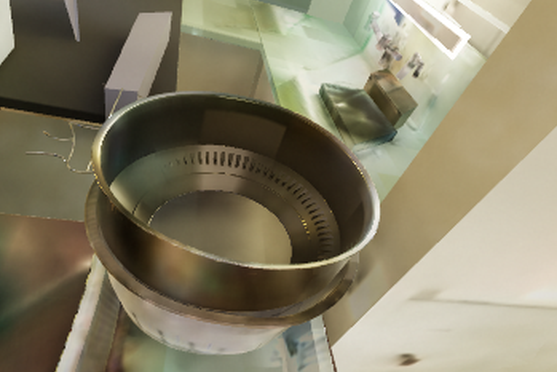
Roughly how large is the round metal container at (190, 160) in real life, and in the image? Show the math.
Real size: about 23.3 cm
Opposite edges: (98, 201), (379, 201)
Apparent size = 379 - 98 = 281 px
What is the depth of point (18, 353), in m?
0.361
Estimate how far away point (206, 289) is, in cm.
24.6
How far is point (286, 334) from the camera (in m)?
0.433
